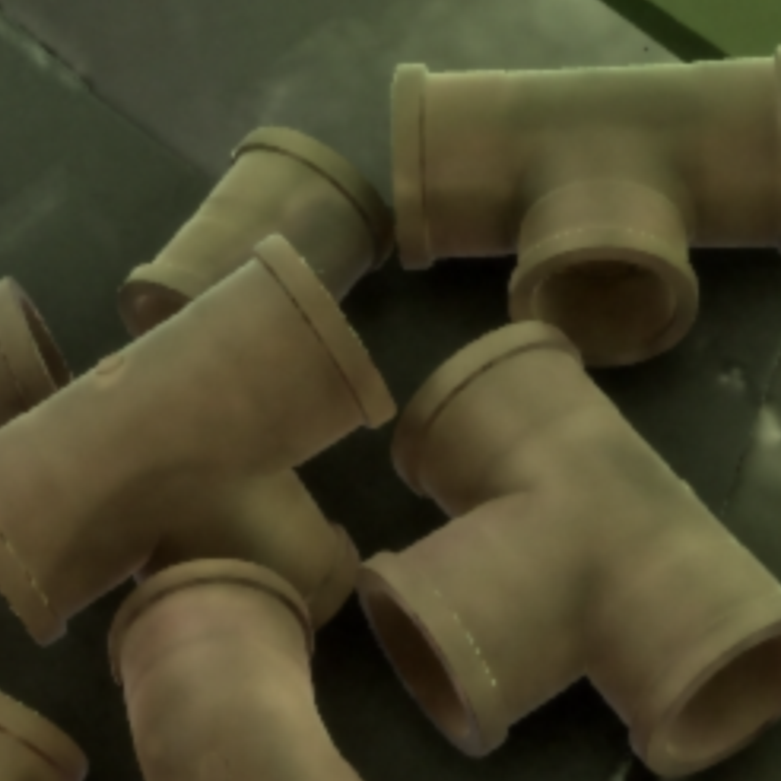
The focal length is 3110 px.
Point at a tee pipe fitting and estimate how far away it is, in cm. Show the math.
Position in the image: (611, 179)
Edge pixels: (598, 67), (613, 364)
Apparent span = √((613 - 598)² + (364 - 67)²) = 297 px
Physical span ≈ 5.1 cm
Depth = focal length · physical span / apparent span = 3110 · 5.1 / 297 = 53.4 cm
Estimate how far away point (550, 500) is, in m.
0.486
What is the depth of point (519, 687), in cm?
48.1
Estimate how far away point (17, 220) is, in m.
0.578
